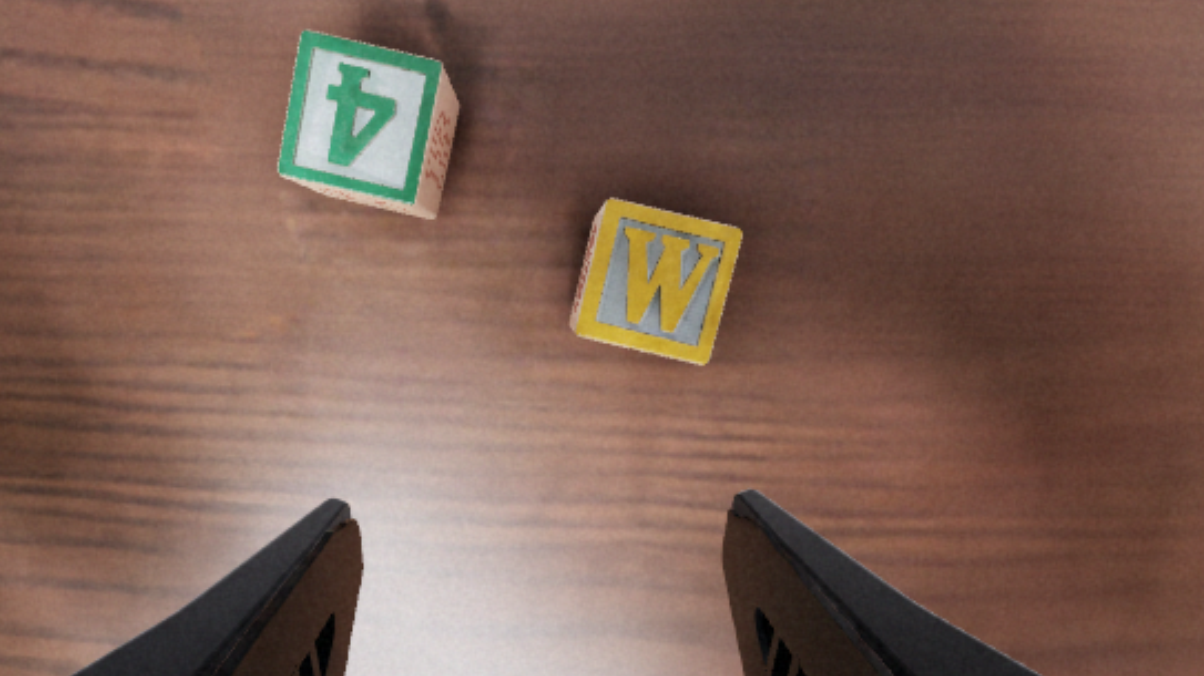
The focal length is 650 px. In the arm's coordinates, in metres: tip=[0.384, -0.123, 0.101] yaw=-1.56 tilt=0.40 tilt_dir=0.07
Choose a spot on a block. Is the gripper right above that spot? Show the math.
Block: pixel (679, 275)
Spot straight below the gripper: (534, 424)
Gap right in the image: about 0.030 m
Gap up in the image: about 0.039 m
Image right, in the arm's axes = (cos(yaw), sin(yaw)) = (cos(-1.56), sin(-1.56)) = (0.011, -1.000)
Image up, in the arm's axes = (-sin(yaw), cos(yaw)) = (1.000, 0.011)
Move = gap right * image right + gap up * image up = 0.030 * (0.011, -1.000) + 0.039 * (1.000, 0.011) = (0.039, -0.030) m
New position = tip + move = (0.384, -0.123) + (0.039, -0.030) = (0.423, -0.153) m
Distance to move = sqrt(0.039^2 + (-0.030)^2) = 0.049 m
Lined up (within 0.02 m)? 0.049 >= 0.02, so no
